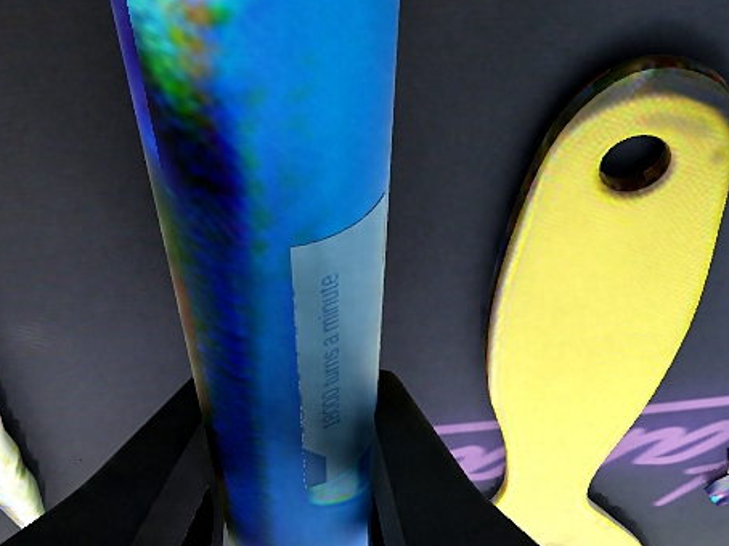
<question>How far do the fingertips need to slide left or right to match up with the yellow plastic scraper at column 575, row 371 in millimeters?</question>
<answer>42mm to the right</answer>
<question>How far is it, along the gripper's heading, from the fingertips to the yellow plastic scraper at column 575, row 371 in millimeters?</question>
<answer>approx. 19mm</answer>
